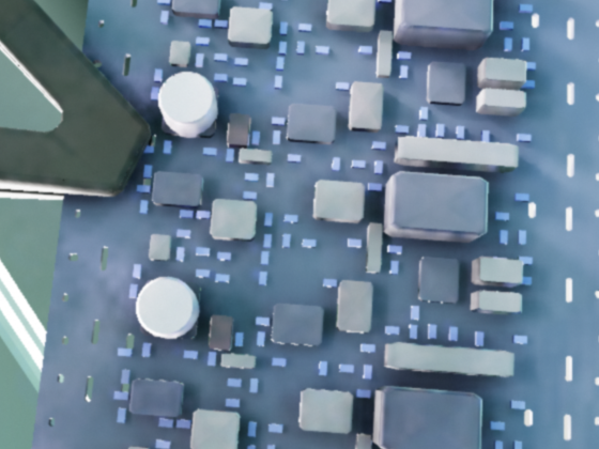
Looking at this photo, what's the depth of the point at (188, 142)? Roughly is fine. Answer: 6 in
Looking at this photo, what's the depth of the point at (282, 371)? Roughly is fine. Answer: 6 in
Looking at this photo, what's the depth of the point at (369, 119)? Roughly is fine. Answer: 6 in
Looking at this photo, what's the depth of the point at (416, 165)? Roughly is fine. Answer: 6 in
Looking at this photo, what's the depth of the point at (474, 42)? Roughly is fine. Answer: 6 in
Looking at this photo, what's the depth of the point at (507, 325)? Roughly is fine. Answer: 6 in
